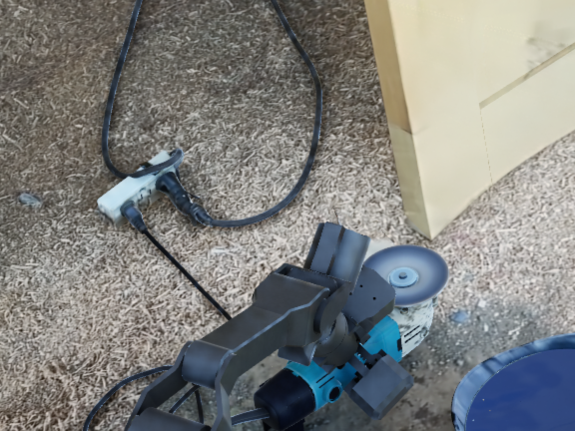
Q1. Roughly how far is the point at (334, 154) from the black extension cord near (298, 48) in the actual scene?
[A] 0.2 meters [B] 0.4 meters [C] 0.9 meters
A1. A

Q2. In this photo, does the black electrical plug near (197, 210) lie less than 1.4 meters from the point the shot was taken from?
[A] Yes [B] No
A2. B

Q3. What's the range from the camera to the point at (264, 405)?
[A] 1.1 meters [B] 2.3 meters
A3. B

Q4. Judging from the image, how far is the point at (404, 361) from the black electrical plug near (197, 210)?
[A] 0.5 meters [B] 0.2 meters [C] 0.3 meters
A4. C

